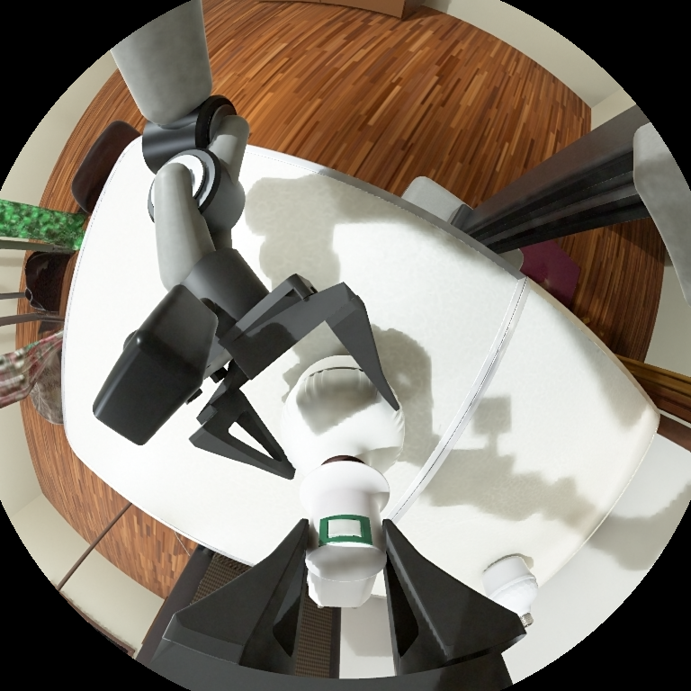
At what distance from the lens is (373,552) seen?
0.247 ft

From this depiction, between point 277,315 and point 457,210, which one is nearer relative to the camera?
point 277,315

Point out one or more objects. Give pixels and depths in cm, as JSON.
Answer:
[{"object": "white plug adapter", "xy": [340, 485], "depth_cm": 10.7}]

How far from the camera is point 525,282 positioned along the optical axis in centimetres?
25.6

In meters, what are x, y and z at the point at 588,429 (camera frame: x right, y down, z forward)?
(0.396, 0.137, 0.277)

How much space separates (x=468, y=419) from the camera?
281 mm

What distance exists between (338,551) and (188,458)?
0.312 metres

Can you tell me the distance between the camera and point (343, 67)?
74.3 cm

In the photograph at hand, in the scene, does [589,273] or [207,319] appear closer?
[207,319]

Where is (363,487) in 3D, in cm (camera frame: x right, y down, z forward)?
(0.8, 6.5, 10.8)

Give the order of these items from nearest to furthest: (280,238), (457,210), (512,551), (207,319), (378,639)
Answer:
(207,319)
(280,238)
(512,551)
(457,210)
(378,639)

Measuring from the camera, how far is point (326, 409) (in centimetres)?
16.1

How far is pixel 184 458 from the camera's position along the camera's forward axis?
289 mm

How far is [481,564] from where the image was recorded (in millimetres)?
322

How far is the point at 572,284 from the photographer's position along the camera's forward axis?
35.31 inches

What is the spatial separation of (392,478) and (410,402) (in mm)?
105

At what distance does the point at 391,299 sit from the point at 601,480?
569 millimetres

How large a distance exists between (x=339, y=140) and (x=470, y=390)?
1053mm
